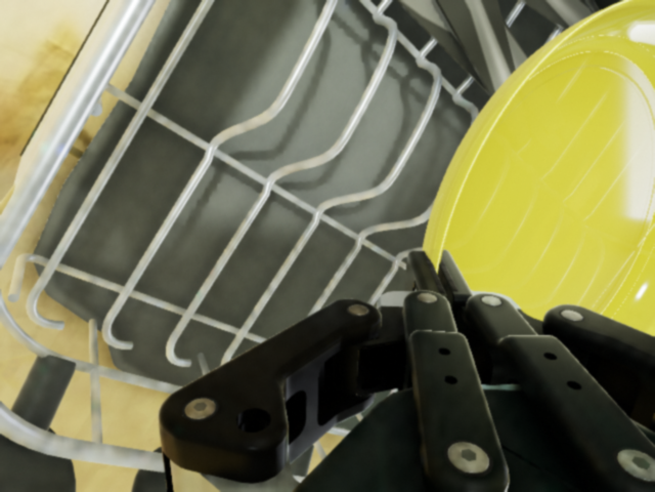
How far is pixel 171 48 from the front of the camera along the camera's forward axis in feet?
0.687

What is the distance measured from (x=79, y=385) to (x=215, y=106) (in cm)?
17.2

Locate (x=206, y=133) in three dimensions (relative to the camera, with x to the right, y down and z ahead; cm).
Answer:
(-5.8, -5.4, 23.0)

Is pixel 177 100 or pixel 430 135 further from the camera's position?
pixel 430 135

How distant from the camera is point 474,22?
8.70 inches

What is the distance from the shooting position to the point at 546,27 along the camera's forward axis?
0.962 feet

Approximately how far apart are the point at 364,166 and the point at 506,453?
0.697 feet

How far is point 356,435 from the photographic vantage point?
8.3cm

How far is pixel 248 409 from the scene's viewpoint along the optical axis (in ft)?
0.279

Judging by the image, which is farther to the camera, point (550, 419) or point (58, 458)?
point (58, 458)

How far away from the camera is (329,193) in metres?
0.273

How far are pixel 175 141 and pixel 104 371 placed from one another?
106 mm

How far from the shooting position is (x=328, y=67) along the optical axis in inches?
9.58

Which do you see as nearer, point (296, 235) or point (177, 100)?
point (177, 100)

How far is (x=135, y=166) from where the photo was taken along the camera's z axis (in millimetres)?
222

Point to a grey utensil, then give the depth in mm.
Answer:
(518, 56), 243 mm

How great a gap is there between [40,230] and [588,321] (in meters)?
0.229

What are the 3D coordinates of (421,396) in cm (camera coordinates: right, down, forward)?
(1.6, 2.6, 8.4)
